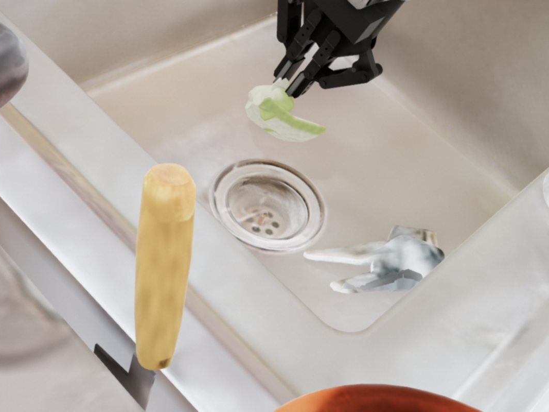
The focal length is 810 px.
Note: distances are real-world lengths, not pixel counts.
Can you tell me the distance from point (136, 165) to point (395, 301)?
1.200 feet

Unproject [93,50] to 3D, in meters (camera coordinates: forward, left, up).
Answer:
(0.774, 0.172, 0.148)

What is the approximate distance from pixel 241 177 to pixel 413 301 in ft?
1.33

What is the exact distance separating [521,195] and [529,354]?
0.421 ft

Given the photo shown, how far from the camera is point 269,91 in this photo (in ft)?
2.67

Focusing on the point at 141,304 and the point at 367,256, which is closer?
the point at 141,304

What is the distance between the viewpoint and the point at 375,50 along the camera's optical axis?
0.94 meters

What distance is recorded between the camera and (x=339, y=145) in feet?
2.88

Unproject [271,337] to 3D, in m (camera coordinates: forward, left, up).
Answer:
(0.399, 0.002, -0.065)

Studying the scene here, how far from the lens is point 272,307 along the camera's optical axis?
41.1 cm

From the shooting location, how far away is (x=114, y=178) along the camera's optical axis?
440mm

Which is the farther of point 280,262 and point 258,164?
point 258,164

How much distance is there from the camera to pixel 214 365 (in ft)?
1.22

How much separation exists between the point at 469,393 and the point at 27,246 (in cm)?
23.3

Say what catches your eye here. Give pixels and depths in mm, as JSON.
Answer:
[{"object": "grey cloth", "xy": [394, 263], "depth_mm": 741}, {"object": "green white scrap", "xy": [265, 106], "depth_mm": 797}, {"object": "knife", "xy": [165, 191], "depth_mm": 299}, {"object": "basin drain strainer", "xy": [280, 204], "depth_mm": 841}]

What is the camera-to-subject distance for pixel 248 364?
14.90 inches

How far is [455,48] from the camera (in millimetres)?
862

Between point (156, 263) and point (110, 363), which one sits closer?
point (156, 263)
